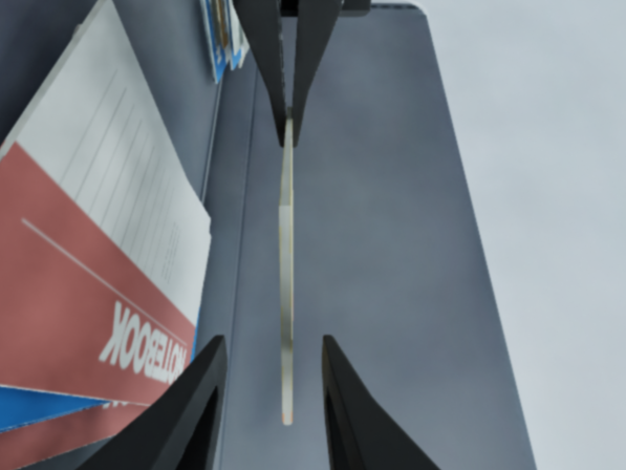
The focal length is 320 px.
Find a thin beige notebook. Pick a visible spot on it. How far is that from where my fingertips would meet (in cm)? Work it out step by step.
Where the fingertips would meet: at (274, 348), depth ≈ 11.1 cm
Thin beige notebook: at (284, 239), depth ≈ 9.2 cm
Ahead = object depth - fingertip depth = 9.2 - 11.1 = -1.9 cm
Right of the fingertips ≈ 0.4 cm
Down from the fingertips ≈ -3.8 cm
Total distance = sqrt(ahead^2 + right^2 + down^2) = sqrt((-1.9)^2 + 0.4^2 + (-3.8)^2) = 4.3 cm
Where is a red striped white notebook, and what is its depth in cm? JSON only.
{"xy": [101, 234], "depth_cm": 15.9}
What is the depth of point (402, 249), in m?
0.40
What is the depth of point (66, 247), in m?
0.14
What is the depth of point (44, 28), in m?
0.15
